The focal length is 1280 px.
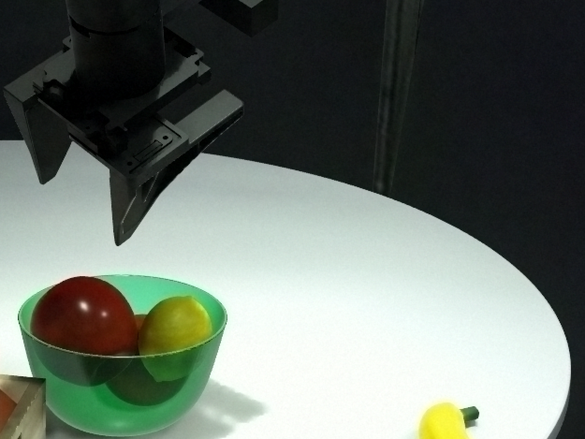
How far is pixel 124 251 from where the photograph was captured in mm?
1287

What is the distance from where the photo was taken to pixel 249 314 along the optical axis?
45.53 inches

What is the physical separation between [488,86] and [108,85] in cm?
104.4

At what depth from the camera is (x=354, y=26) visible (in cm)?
173.3

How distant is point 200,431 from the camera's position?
0.947 meters

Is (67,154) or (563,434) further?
(563,434)

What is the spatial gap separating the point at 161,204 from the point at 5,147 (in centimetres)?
28.8

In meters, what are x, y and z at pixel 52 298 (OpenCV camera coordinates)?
(-0.168, 0.055, 0.890)

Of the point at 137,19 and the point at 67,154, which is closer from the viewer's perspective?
the point at 137,19

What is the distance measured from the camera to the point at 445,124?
175.9 cm

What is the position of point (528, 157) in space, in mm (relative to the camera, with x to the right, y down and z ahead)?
(326, -86, 1786)

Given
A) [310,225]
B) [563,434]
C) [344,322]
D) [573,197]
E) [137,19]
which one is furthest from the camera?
[563,434]

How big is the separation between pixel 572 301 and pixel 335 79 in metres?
0.476

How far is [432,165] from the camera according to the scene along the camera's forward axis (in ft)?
5.833

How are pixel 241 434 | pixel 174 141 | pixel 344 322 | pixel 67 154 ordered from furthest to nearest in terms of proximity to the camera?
pixel 67 154 > pixel 344 322 > pixel 241 434 > pixel 174 141

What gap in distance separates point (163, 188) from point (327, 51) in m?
0.946

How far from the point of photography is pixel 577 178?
5.912 ft

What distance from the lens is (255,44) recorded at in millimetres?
1738

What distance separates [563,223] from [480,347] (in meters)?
0.742

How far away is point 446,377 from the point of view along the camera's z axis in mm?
1062

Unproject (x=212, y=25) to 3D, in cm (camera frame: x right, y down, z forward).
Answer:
(-10.8, -26.3, 172.7)

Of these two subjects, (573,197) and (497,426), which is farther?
(573,197)

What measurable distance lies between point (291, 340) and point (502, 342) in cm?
18.7
